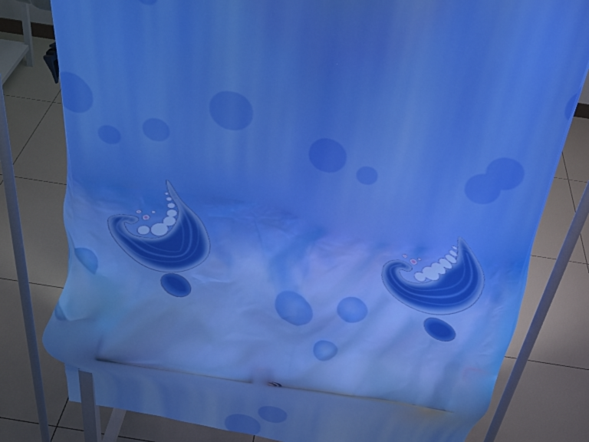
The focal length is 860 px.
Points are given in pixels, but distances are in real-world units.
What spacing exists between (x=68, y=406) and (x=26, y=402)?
0.139 meters

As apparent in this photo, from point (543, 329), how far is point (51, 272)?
1.919 meters

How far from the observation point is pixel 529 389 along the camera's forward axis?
3.086 metres

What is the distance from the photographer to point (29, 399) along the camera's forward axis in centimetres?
283.4

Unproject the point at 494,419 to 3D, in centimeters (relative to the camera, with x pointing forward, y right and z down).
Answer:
(197.8, 46.2, 45.8)

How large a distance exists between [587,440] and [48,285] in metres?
2.027

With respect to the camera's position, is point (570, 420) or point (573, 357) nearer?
point (570, 420)

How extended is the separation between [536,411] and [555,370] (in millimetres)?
230

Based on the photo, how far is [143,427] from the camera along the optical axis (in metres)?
2.794

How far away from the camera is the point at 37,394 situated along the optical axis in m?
2.107

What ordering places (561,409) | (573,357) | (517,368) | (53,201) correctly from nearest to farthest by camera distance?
(517,368) < (561,409) < (573,357) < (53,201)

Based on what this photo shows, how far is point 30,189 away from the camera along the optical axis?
3.665 m

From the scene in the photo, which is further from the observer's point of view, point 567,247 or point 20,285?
point 20,285

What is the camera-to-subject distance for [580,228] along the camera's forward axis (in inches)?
62.90

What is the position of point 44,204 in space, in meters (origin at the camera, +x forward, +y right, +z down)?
(3.597, -1.052, -0.069)

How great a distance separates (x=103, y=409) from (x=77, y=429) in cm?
11.1

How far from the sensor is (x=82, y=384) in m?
2.184

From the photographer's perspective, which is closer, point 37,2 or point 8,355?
point 37,2

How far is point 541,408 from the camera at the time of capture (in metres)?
3.023

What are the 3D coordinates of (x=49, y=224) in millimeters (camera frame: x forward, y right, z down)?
(3505, -1004, 14)

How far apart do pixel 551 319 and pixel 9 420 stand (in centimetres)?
204.2

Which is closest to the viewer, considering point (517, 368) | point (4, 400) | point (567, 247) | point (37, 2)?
point (567, 247)

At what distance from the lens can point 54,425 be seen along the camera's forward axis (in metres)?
2.767
